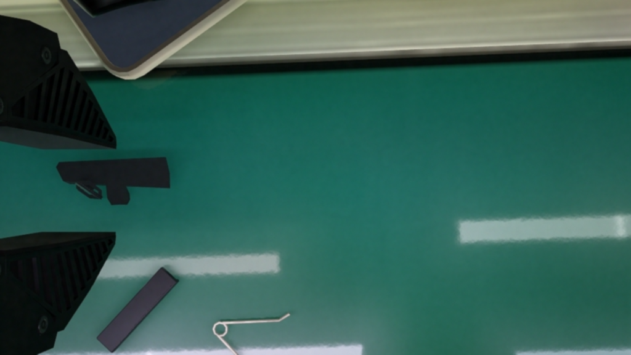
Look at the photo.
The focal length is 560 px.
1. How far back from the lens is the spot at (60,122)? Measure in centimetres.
approx. 16 centimetres
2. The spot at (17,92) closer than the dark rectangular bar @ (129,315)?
yes
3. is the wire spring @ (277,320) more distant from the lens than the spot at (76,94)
yes
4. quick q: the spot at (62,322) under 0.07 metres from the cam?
no
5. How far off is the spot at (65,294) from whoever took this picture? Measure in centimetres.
approx. 17 centimetres
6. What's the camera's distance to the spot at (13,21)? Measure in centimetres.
approx. 14 centimetres
